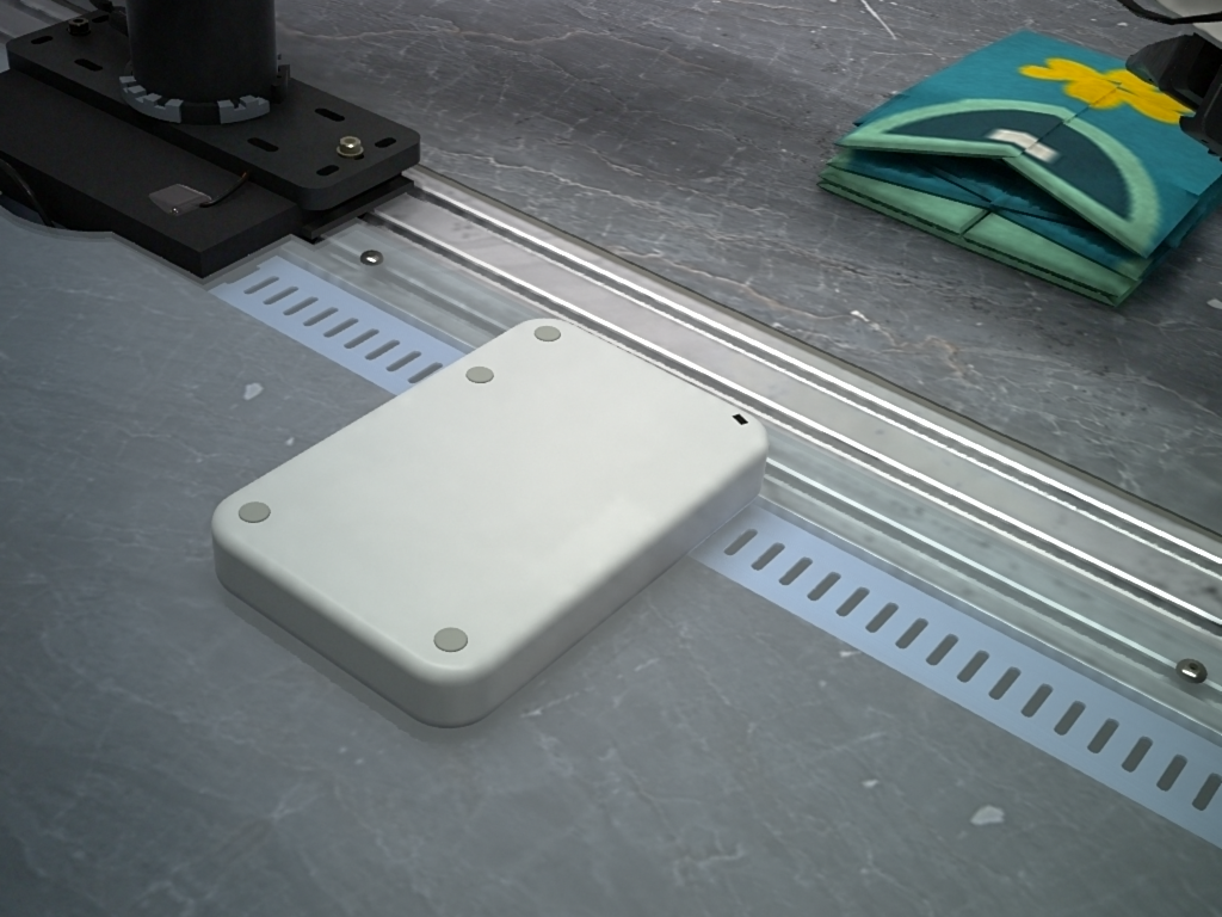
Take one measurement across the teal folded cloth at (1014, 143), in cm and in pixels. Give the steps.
True size ≈ 15.3 cm
Endpoints: (895, 95), (1204, 219)
Size in the image = √((1204 − 895)² + (219 − 95)²) = 333 px
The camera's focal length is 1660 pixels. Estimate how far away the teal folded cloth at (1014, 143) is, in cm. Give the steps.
Depth = focal length × true size ÷ size in the image = 1660 × 15.3 ÷ 333 = 76.3 cm
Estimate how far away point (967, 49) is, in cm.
89.5
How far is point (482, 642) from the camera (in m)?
0.467
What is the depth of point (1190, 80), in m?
0.539
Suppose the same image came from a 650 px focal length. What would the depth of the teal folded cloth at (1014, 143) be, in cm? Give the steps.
Depth = focal length × true size ÷ size in the image = 650 × 15.3 ÷ 333 = 29.9 cm
